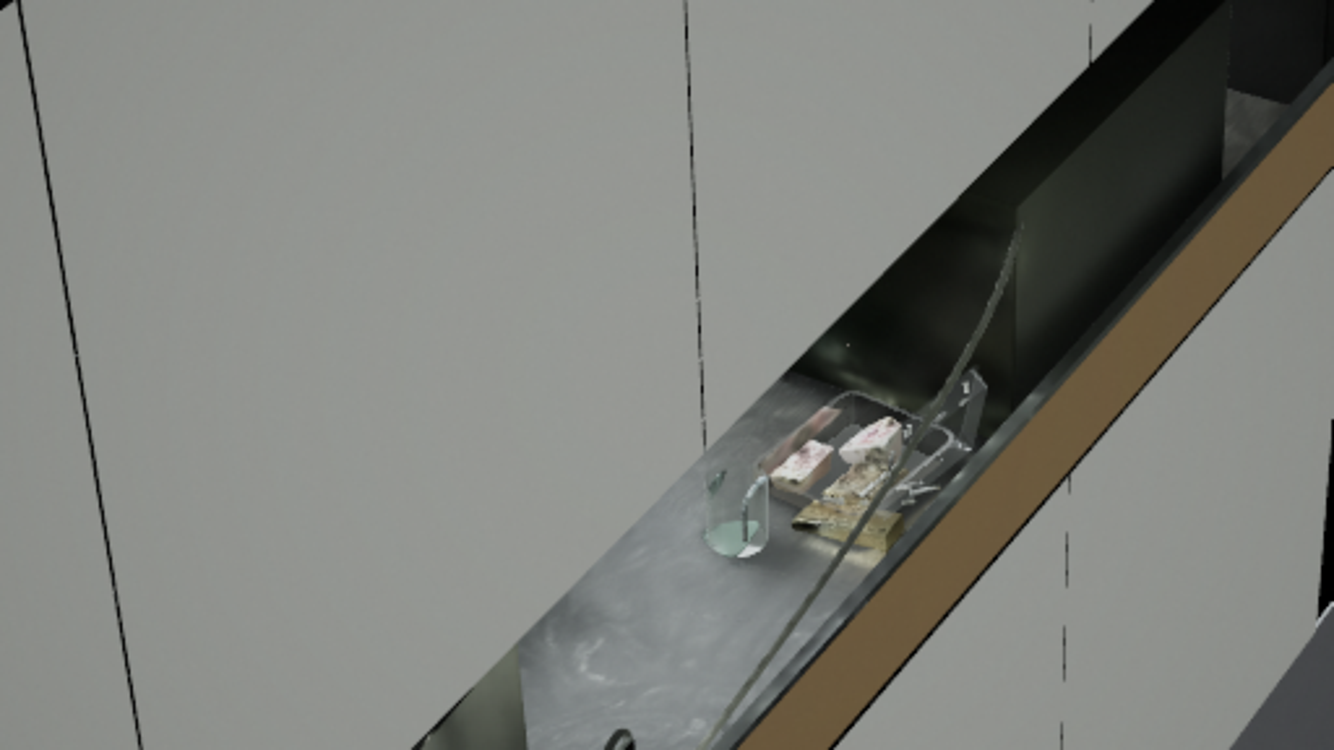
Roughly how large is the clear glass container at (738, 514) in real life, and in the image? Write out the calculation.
Physical span ≈ 10.7 cm
Edge pixels: (736, 461), (736, 556)
Span in pixels = 556 − 461 = 95 px
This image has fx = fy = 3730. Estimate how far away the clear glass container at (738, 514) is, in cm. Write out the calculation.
Distance from the camera = focal length × physical span ÷ span in pixels = 3730 × 10.7 ÷ 95 = 420.1 cm
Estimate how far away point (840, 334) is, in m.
4.349
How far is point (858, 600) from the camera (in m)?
3.940
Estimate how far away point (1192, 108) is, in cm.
445.6
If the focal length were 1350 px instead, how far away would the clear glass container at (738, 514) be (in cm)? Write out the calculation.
Distance from the camera = focal length × physical span ÷ span in pixels = 1350 × 10.7 ÷ 95 = 152.1 cm
